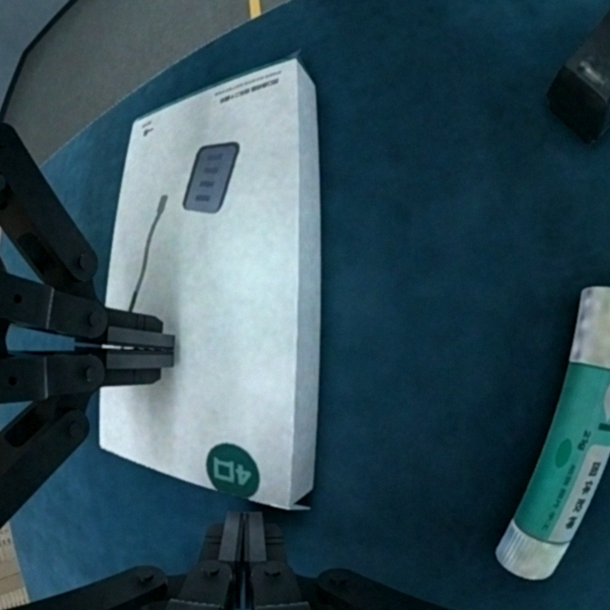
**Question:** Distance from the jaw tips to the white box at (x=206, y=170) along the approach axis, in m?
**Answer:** Close to 0.024 m.

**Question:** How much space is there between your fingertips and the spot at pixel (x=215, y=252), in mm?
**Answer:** I estimate 116 mm.

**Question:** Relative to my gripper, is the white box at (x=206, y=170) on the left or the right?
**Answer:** left

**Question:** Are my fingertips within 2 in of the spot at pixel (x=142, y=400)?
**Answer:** No.

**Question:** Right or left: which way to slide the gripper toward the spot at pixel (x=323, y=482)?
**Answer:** Pretty sure it's right.

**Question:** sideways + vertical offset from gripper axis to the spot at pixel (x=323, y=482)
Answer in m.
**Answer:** The alignment correction needed for the spot at pixel (x=323, y=482) in the gripper frame is 0.031 m right and 0.021 m up.

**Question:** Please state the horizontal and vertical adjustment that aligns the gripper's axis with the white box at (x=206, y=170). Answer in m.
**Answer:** Move the gripper 0.018 m left and 0.153 m up.

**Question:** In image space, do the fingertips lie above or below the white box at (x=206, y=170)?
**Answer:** The fingertips appear below the white box at (x=206, y=170) in the image.

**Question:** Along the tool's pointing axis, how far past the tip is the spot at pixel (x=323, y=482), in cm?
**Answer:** 1.0 cm.

